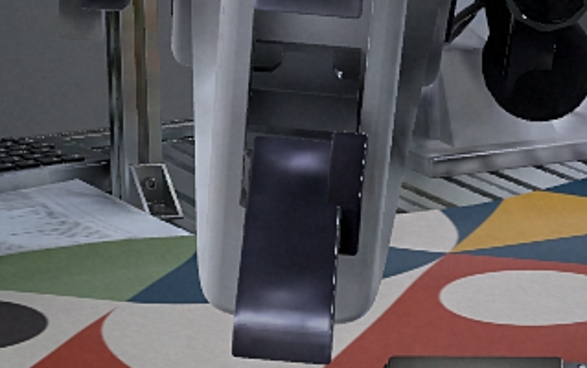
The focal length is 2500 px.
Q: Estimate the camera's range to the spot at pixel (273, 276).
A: 43 cm
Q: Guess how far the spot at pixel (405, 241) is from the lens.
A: 172 cm
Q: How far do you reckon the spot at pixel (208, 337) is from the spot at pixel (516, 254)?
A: 27 cm
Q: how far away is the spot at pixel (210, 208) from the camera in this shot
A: 51 cm
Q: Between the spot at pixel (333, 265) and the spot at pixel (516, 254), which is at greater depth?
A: the spot at pixel (516, 254)
